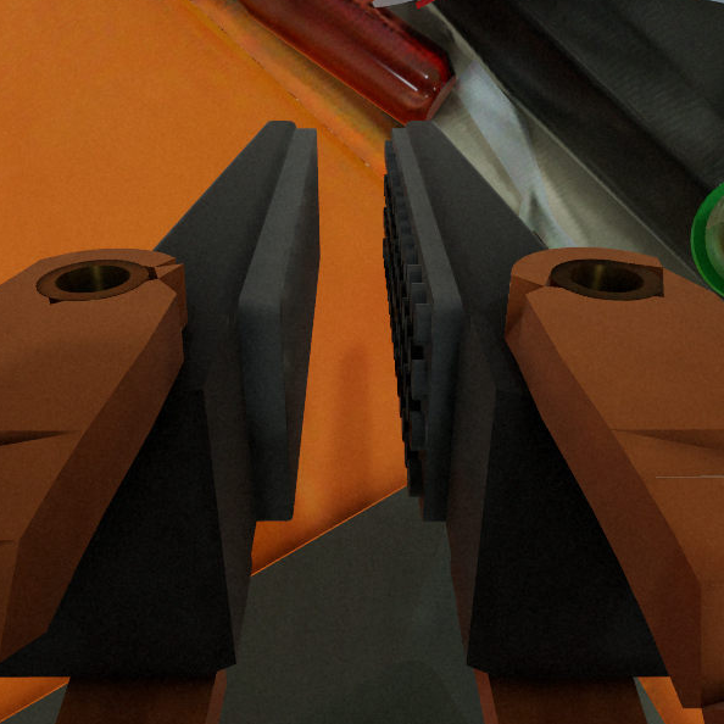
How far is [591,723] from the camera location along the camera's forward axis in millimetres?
47

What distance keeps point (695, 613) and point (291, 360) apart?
43 millimetres

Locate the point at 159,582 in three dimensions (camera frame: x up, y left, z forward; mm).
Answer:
(-14, 12, 44)

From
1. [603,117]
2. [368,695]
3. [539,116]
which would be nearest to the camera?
[368,695]

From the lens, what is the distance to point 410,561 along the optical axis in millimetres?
186

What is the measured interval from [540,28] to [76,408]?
0.19 meters

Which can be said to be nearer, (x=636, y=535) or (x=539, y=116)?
(x=636, y=535)

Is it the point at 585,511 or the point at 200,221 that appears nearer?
the point at 585,511

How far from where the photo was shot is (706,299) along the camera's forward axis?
3.8cm

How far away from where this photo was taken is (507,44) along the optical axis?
0.668 ft

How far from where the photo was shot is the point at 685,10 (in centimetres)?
19.0

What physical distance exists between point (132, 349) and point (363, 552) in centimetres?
16.7

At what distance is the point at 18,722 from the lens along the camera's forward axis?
191 millimetres

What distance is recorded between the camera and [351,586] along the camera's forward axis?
187mm

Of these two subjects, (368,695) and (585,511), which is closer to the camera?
(585,511)

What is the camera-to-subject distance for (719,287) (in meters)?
0.18

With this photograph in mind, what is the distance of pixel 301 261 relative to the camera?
73 millimetres

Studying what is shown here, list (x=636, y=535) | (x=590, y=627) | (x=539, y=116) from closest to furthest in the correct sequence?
(x=636, y=535), (x=590, y=627), (x=539, y=116)

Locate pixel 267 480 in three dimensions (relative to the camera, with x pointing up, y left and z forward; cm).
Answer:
(-1.0, 0.8, 5.8)

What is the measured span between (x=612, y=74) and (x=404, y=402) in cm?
15.2

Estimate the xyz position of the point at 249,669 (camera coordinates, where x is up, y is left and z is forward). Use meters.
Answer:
(-0.077, 0.028, 0.181)
